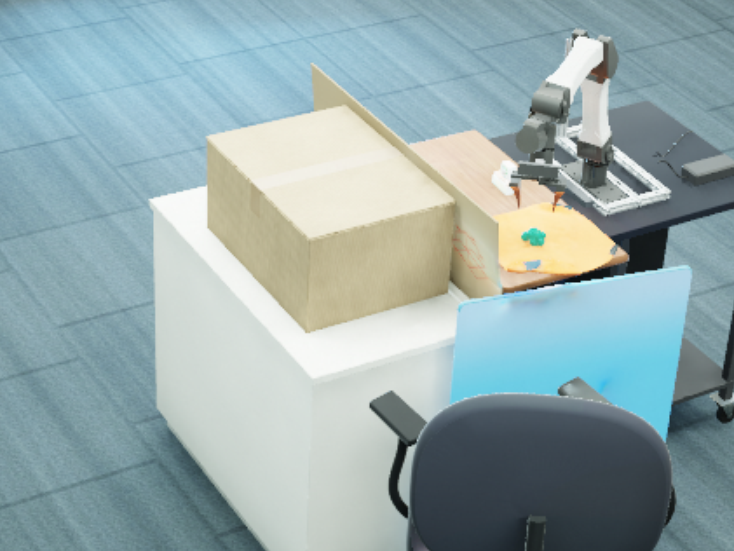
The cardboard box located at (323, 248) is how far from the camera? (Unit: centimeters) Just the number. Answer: 417
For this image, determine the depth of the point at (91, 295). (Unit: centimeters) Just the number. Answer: 558
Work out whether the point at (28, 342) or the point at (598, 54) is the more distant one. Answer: point at (28, 342)
